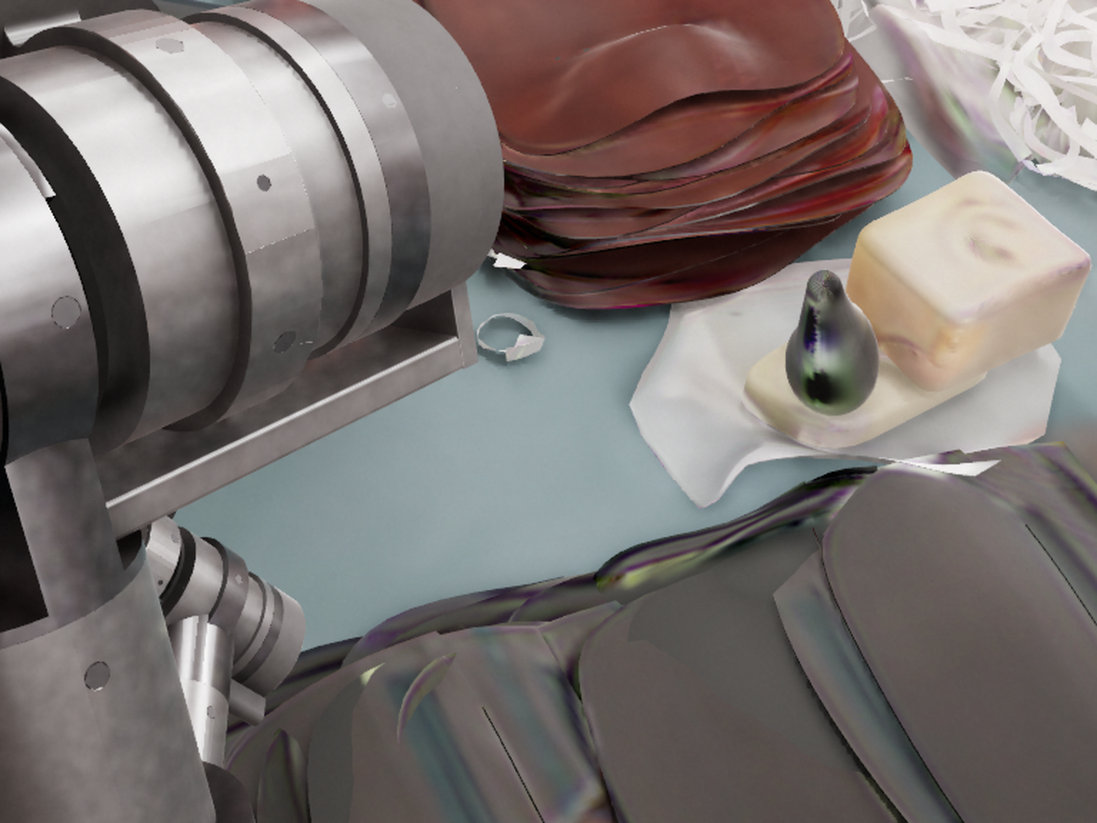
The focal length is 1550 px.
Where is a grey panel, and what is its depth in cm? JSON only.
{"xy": [529, 715], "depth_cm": 86.2}
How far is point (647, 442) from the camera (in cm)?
103.3
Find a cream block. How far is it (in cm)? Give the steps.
Pixel: (946, 273)
Endpoints: (928, 195), (1010, 359)
Size in the image = sqrt((1010 - 928)**2 + (359 - 195)**2) = 183 px
Actual size ~ 12.5 cm
Depth = focal length * actual size / size in the image = 1550 * 12.5 / 183 = 105.9 cm
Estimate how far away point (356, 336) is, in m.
0.424
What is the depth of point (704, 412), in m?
1.051
